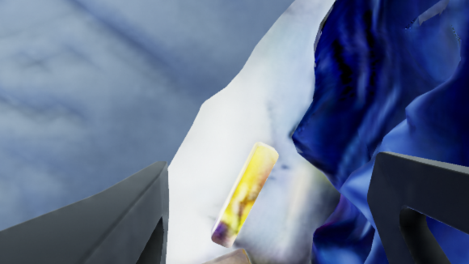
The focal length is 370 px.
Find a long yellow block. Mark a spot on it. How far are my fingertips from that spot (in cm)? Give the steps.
Where the fingertips would meet: pixel (268, 180), depth ~ 9.3 cm
Long yellow block: pixel (233, 207), depth ~ 28.1 cm
Forward = object depth - fingertip depth = 28.1 - 9.3 = 18.8 cm
Right of the fingertips ~ 0.7 cm
Down from the fingertips ~ 4.6 cm
Total distance = sqrt(forward**2 + right**2 + down**2) = sqrt(18.8**2 + 0.7**2 + 4.6**2) = 19.4 cm
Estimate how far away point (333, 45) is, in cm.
25.6
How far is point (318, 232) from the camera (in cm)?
27.5
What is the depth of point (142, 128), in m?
0.18
